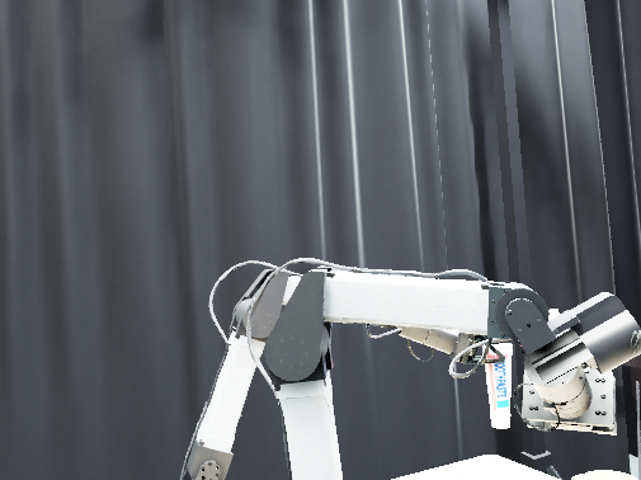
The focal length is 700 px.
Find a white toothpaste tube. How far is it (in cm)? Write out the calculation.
Position in the image: (496, 380)
Edges: (496, 427), (499, 344)
Size in the image = sqrt((499 - 496)**2 + (427 - 344)**2) = 83 px
Real size ~ 15.5 cm
Depth = focal length * real size / size in the image = 700 * 15.5 / 83 = 130.7 cm
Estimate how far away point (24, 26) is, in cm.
216.8
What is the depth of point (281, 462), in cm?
215.9
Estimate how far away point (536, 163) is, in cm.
250.1
